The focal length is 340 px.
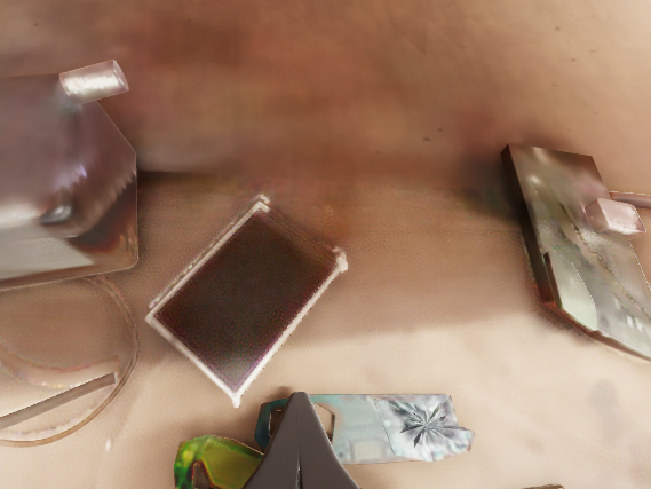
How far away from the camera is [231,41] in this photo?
17.3 centimetres

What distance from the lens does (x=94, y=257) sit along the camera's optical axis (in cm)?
10.9

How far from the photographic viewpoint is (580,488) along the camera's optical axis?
4.12 inches

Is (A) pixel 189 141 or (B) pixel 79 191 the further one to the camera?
(A) pixel 189 141

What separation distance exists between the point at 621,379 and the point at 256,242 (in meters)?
0.130

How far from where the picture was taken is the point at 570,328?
122mm

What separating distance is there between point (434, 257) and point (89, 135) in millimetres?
125

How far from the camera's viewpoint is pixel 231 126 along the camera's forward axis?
0.152 meters

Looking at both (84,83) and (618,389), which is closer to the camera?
(84,83)

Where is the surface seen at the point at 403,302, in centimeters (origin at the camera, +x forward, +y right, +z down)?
(12.4, 2.7, 2.0)

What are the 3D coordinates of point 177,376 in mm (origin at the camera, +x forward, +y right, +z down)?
(112, -48, 43)

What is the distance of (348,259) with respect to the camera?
12.9 centimetres

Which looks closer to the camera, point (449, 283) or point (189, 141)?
point (449, 283)

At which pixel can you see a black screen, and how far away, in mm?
[225, 323], 115 mm

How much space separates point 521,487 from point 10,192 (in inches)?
6.47

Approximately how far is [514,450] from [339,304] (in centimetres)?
6.8

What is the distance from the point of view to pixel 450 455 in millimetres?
102

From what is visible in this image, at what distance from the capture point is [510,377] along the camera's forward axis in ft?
0.379

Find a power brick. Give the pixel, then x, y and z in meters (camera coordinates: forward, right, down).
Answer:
(53, 157), at (0.093, -0.076, -0.024)
